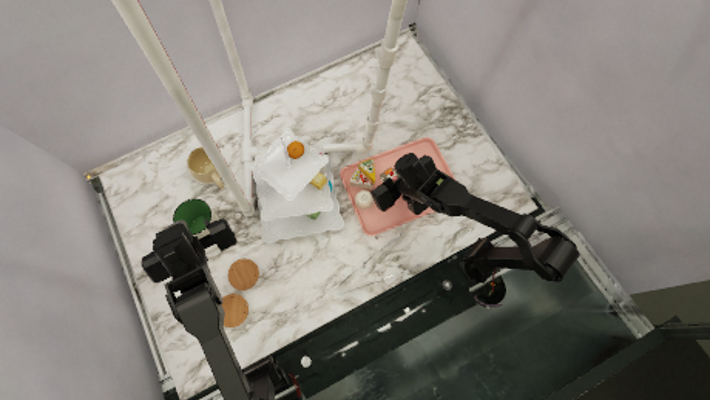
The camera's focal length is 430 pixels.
From the lens, point column 269, row 121 is about 134.7 cm away.
From the lens, point column 449, row 99 is about 139.7 cm away.
From the lens, point column 445, row 371 is about 113.9 cm away.
